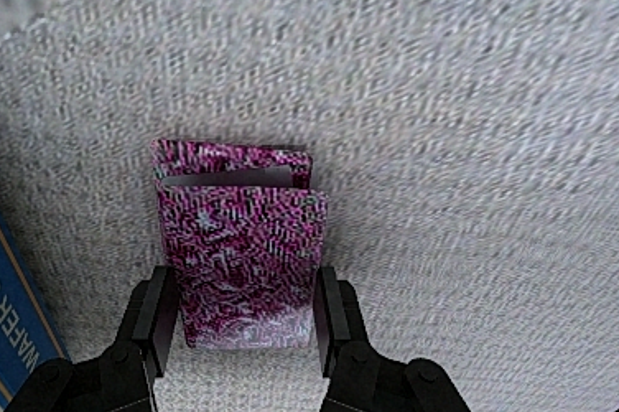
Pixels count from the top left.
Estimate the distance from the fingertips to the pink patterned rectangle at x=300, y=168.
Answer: 2.0 inches
